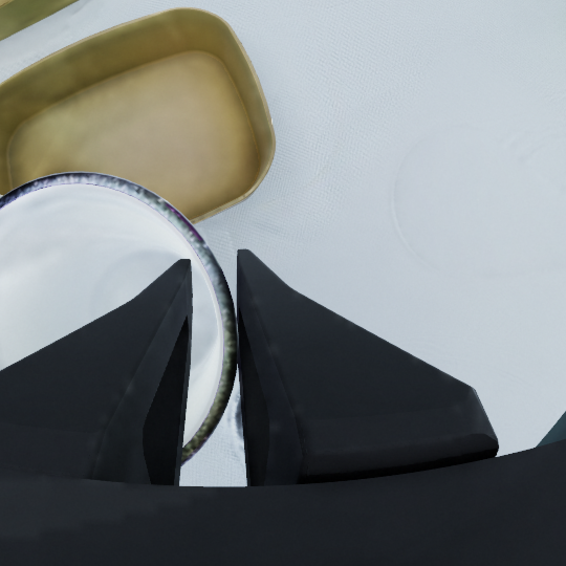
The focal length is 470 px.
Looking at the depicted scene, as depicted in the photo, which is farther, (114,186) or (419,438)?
(114,186)

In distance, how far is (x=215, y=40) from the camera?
9.12 inches

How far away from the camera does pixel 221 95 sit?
0.823 ft

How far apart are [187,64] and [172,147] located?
0.05 meters

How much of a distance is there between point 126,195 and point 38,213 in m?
0.03

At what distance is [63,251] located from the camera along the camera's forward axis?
5.43 inches

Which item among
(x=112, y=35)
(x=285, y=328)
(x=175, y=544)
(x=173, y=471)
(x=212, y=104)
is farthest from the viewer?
(x=212, y=104)

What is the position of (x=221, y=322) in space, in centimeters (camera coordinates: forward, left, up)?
(9.9, 1.3, -0.9)

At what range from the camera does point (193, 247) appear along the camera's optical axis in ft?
0.32

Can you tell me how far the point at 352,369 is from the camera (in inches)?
1.93

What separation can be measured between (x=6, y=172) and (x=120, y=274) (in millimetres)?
140

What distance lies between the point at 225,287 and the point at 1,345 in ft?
0.24

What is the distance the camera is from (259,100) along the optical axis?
8.50 inches

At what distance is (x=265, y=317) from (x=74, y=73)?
0.787ft

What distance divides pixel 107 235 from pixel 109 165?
0.13 meters

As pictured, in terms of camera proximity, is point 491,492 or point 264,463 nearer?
point 491,492

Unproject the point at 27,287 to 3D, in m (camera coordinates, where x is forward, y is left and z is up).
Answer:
(0.131, 0.079, -0.003)

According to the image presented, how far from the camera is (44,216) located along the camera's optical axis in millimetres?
112

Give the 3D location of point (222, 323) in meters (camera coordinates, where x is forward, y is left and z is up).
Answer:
(0.099, 0.013, -0.009)

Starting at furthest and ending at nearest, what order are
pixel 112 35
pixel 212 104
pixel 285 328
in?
pixel 212 104
pixel 112 35
pixel 285 328

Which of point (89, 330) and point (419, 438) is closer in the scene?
point (419, 438)

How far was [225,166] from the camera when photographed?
0.826ft

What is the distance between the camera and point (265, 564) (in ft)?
0.11
